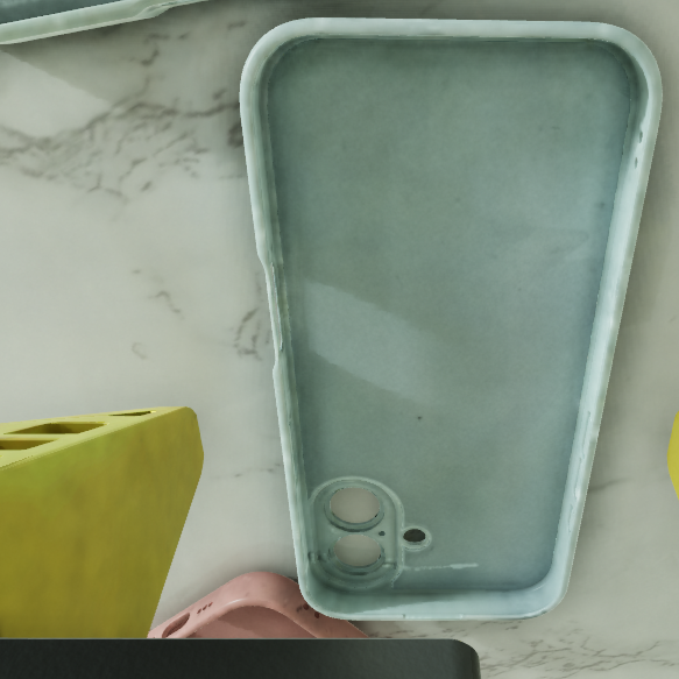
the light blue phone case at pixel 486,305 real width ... 7.6 centimetres.
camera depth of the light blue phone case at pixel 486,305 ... 13.3 centimetres.
